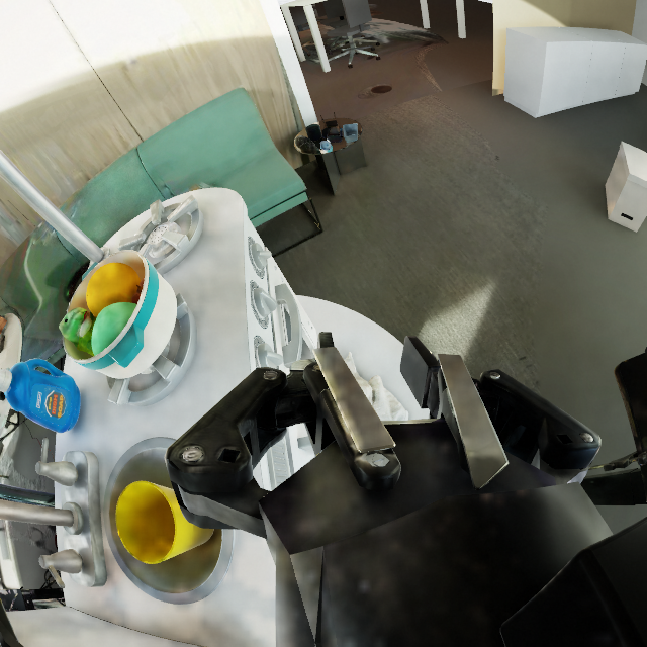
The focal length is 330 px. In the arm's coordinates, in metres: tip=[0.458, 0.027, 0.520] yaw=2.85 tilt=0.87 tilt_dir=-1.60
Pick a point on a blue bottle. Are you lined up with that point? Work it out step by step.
Blue bottle: pixel (30, 398)
Spot straight below the gripper: (397, 447)
Offset right in the picture ≈ -0.354 m
Offset up in the picture ≈ -0.028 m (measured in the arm's xy plane; from this camera angle, the point appears above the landing spot)
Picture right, in the arm's axes = (cos(yaw), sin(yaw)) = (cos(2.85), sin(2.85)) = (-0.958, 0.287)
Picture up, in the arm's axes = (-sin(yaw), cos(yaw)) = (-0.287, -0.958)
Move = offset right × picture right + offset up × picture up = -0.354 × (-0.958, 0.287) + (-0.028) × (-0.287, -0.958) = (0.347, -0.075) m
Target = tip + move = (0.458, 0.027) + (0.347, -0.075) = (0.805, -0.048) m
Distance to move = √(0.347² + (-0.075)²) = 0.355 m
Lined up (within 0.02 m)? 0.355 ≥ 0.02, so no
